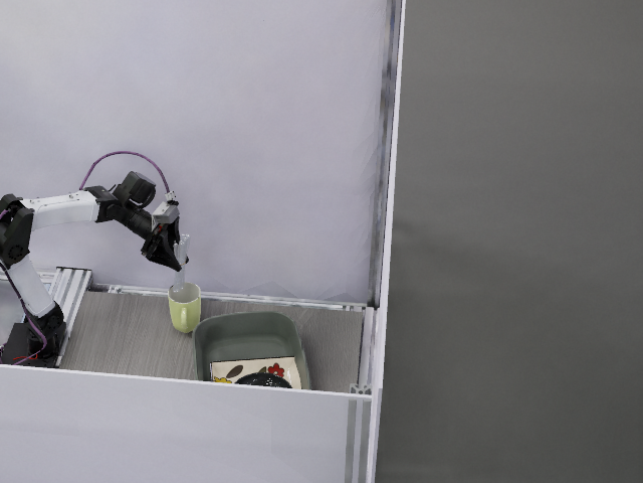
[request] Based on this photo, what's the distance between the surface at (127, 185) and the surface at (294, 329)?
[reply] 0.52 m
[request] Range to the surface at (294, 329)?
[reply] 2.98 m
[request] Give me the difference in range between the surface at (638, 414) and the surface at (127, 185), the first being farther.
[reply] 1.04 m
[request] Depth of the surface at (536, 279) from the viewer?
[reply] 4.40 m
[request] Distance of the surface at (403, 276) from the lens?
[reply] 4.39 m
